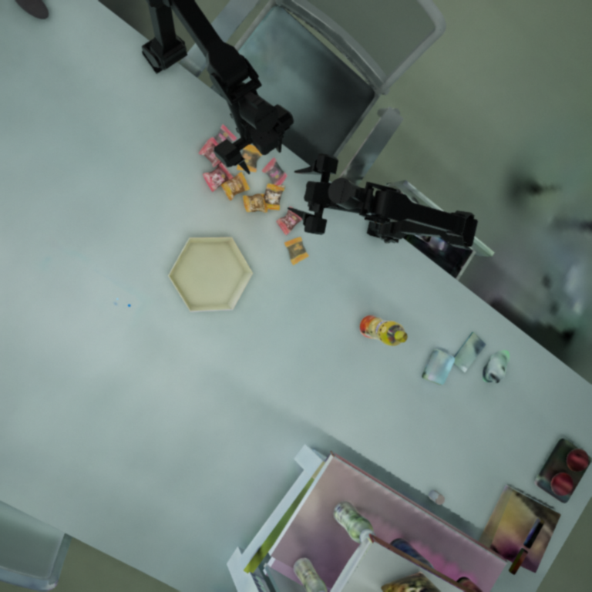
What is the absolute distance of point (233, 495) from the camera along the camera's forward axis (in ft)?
6.130

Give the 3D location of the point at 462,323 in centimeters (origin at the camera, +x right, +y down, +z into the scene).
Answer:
(52.6, 8.6, 204.5)

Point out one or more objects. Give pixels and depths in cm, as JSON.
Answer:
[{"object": "flat rectangular block", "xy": [460, 357], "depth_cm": 204.4}, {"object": "pink candy packet", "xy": [216, 177], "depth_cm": 174.5}, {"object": "hexagonal bowl", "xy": [205, 287], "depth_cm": 178.6}]

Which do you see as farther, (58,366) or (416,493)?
(416,493)

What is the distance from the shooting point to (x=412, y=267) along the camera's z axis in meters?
1.975

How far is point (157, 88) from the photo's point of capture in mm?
1706

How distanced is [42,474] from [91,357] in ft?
1.089

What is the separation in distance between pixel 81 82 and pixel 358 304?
3.169ft

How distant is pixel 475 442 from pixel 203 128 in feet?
4.239

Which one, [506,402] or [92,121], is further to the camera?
[506,402]

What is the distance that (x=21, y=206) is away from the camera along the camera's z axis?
1633 millimetres

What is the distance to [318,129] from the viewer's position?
213.7 cm

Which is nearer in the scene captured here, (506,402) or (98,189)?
(98,189)

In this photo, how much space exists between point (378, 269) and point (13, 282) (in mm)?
1010

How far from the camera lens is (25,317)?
1660mm

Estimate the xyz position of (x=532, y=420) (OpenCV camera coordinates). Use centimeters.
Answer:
(78.5, 41.4, 215.7)

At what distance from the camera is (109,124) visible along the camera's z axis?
1679mm

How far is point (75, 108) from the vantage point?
1.651m
